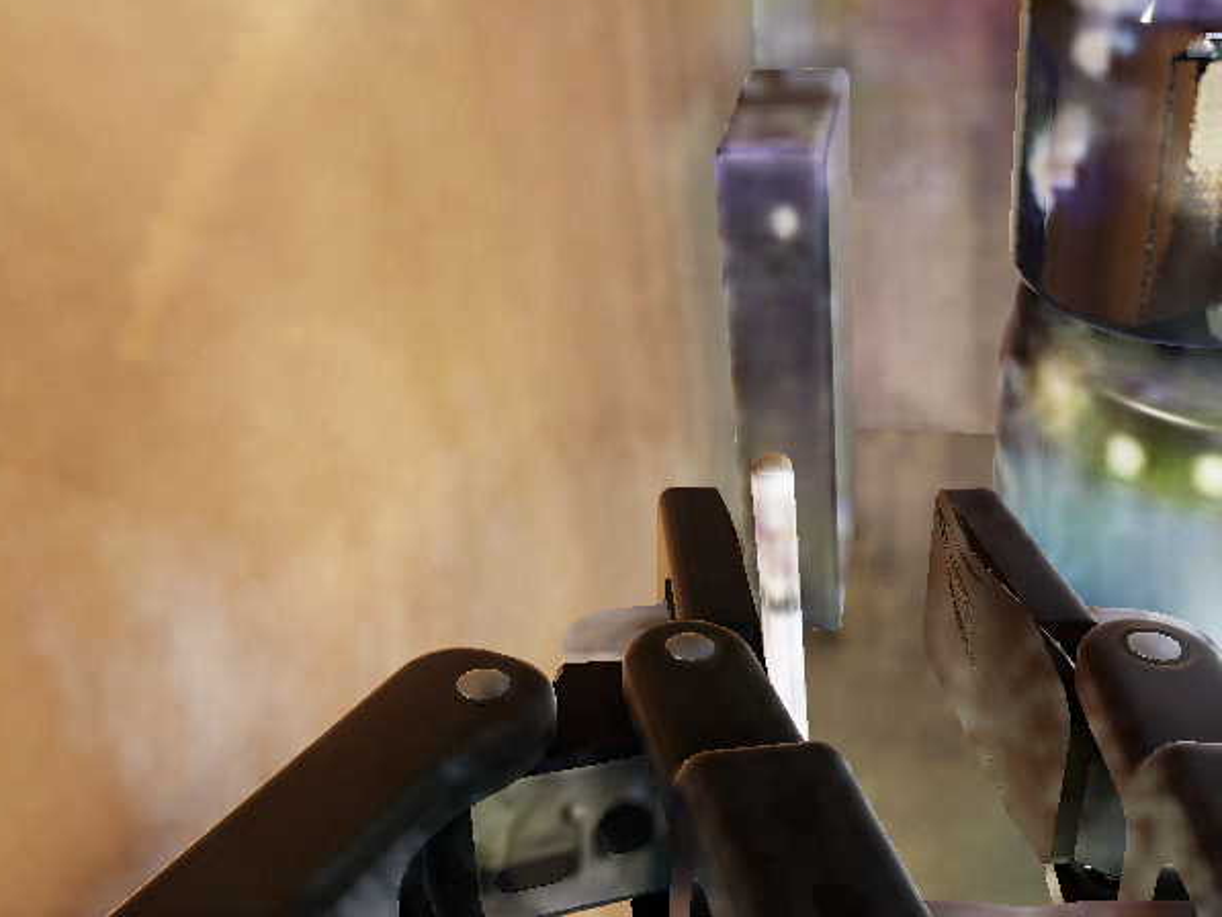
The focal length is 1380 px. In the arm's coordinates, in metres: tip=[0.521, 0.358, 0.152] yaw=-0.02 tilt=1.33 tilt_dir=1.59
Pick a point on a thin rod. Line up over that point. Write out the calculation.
Thin rod: pixel (778, 561)
Going straight down, the gripper lands: below the picture
Error right in the picture ≈ -0.005 m
Error up in the picture ≈ 0.007 m
Picture right, in the arm's axes = (cos(yaw), sin(yaw)) = (cos(-0.02), sin(-0.02)) = (1.000, -0.020)
Picture up, in the arm's axes = (-sin(yaw), cos(yaw)) = (0.020, 1.000)
Move = error right × picture right + error up × picture up = -0.005 × (1.000, -0.020) + 0.007 × (0.020, 1.000) = (-0.005, 0.007) m
Target = tip + move = (0.521, 0.358) + (-0.005, 0.007) = (0.516, 0.365) m
Distance to move = √((-0.005)² + 0.007²) = 0.009 m
Lined up already (within 0.02 m)? 0.009 < 0.02, so yes
